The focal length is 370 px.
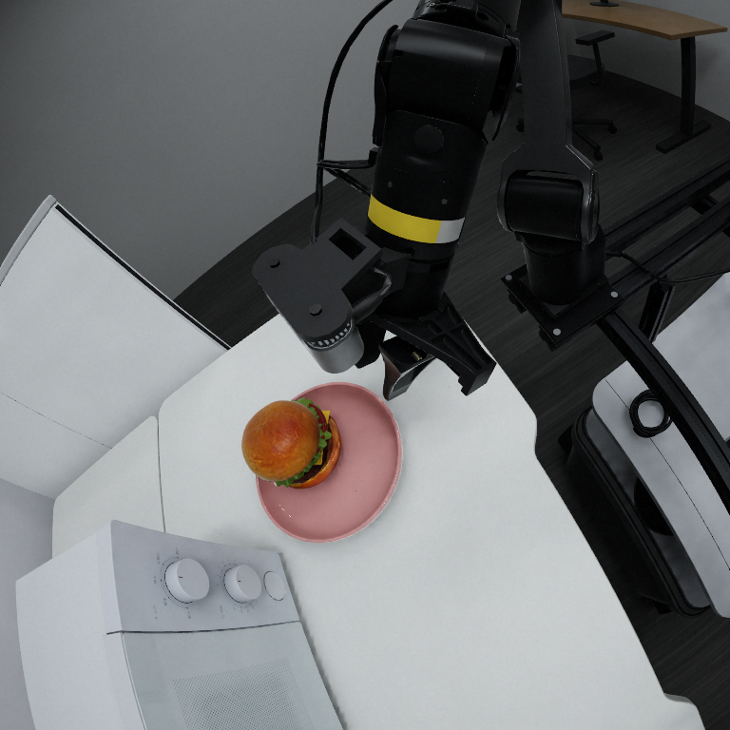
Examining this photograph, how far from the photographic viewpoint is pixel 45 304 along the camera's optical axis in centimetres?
44.8

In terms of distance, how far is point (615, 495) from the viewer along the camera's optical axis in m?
0.56

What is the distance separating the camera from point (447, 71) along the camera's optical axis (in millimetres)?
119

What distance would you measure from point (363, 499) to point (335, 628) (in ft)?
0.54

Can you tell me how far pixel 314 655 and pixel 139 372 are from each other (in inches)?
23.37

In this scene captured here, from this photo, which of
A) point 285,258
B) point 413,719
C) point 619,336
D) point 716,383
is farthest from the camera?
point 716,383

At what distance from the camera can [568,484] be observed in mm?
938

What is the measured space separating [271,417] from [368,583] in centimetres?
22.2

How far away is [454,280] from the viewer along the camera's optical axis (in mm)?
1489

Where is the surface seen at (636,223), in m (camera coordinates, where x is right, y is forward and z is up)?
(0.394, 0.401, 0.205)

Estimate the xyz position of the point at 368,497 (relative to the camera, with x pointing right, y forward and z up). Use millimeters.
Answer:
(4, 412, -156)

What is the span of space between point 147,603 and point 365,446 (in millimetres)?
307

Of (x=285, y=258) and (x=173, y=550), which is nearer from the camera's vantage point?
(x=285, y=258)

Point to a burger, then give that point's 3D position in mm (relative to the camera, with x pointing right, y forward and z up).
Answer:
[302,461], at (-69, 392, -107)

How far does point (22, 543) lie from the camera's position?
61.7 cm

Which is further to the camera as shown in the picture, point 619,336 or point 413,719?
point 619,336

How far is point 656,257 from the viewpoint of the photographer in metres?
0.37

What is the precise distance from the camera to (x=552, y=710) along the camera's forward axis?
0.21m
